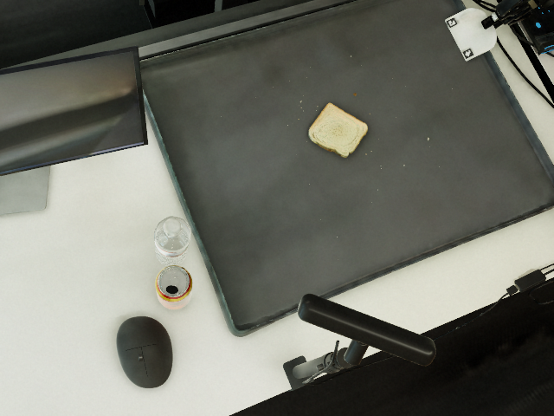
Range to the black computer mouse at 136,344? About 1.13 m.
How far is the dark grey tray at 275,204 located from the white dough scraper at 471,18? About 0.67 m.
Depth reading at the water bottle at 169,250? About 1.10 m.
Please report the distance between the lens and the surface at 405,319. About 1.27 m.
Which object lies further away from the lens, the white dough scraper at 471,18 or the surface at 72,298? The white dough scraper at 471,18.
